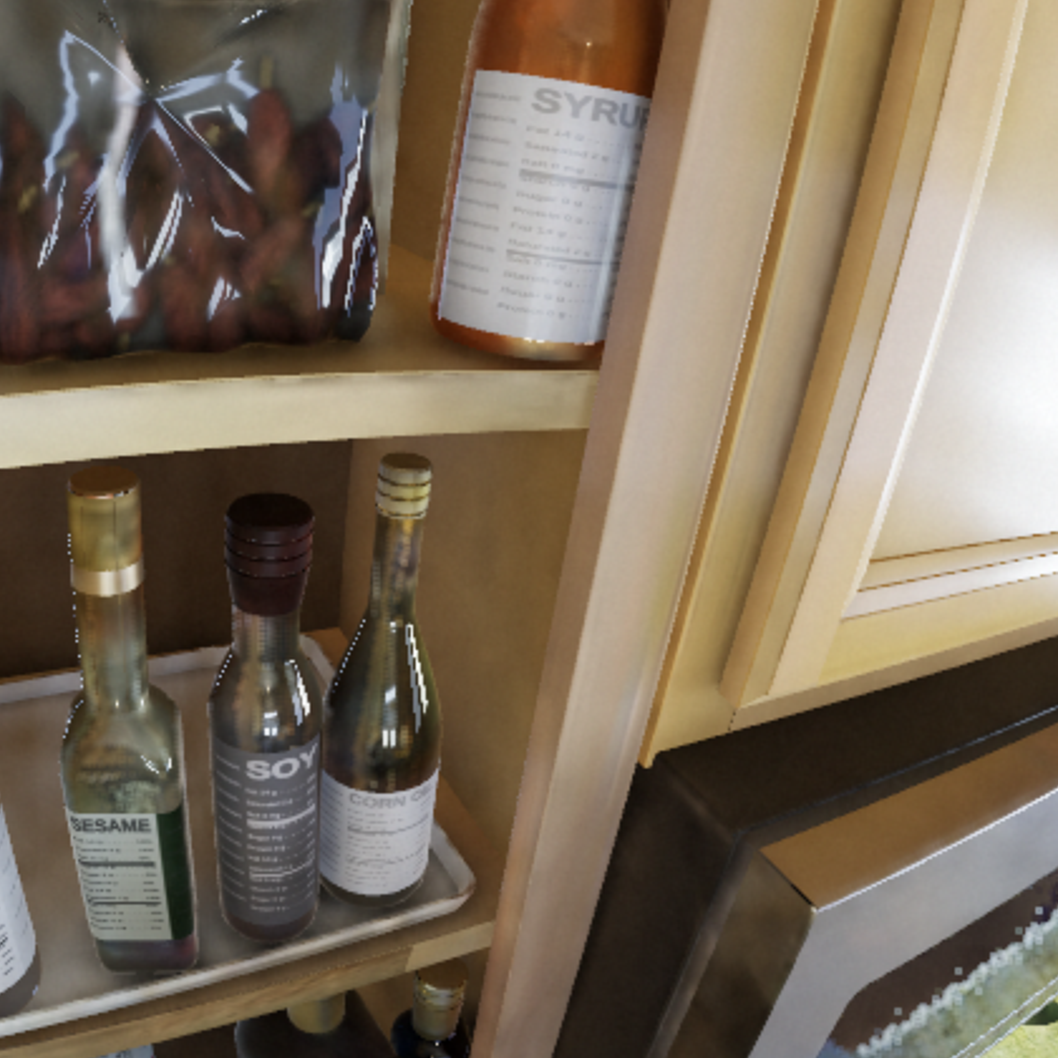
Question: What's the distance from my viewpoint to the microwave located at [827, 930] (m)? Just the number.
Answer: 0.338

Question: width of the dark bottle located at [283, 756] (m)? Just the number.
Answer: 0.043

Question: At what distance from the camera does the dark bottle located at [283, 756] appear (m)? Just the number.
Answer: 0.340

